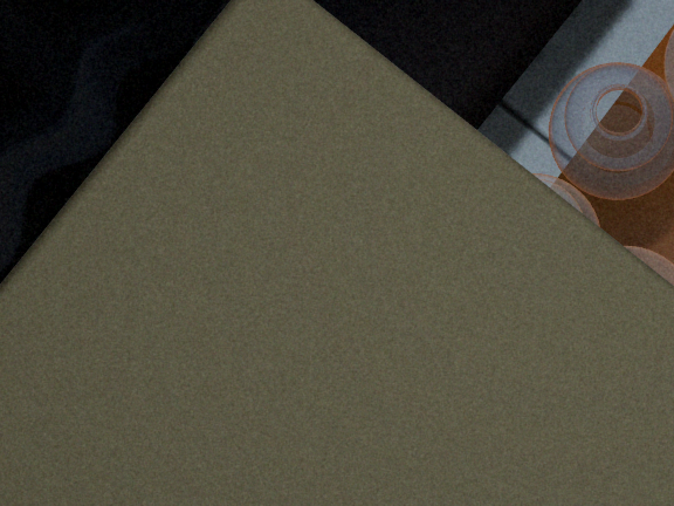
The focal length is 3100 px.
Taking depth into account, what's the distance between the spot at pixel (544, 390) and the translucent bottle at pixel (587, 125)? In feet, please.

3.2

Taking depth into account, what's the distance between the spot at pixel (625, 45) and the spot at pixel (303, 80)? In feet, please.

4.6

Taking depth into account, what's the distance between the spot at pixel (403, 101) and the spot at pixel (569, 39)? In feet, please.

4.6

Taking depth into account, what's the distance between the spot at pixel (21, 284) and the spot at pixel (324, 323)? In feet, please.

0.4

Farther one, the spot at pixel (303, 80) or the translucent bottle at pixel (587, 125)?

translucent bottle at pixel (587, 125)

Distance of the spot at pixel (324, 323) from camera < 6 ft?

Yes.

